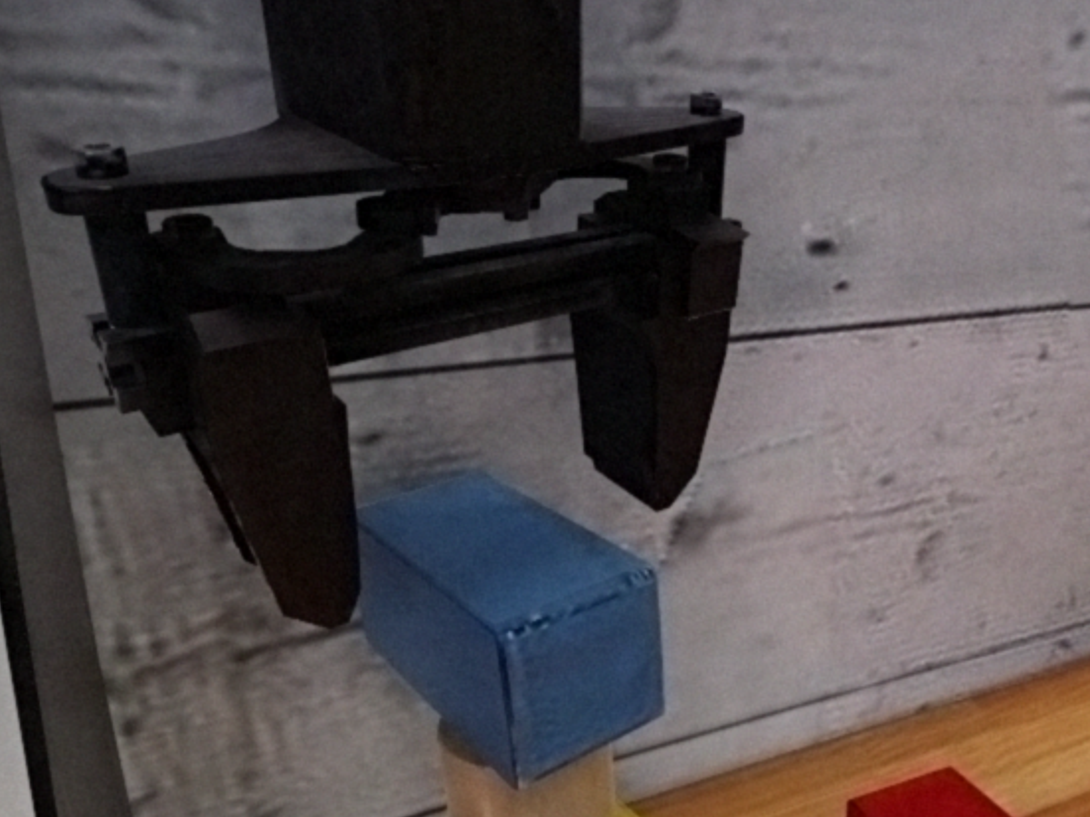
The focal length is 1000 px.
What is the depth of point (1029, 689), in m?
0.313
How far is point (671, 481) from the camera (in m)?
0.177
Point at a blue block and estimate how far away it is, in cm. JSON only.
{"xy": [461, 634], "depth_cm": 15.2}
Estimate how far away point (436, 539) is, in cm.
17.0
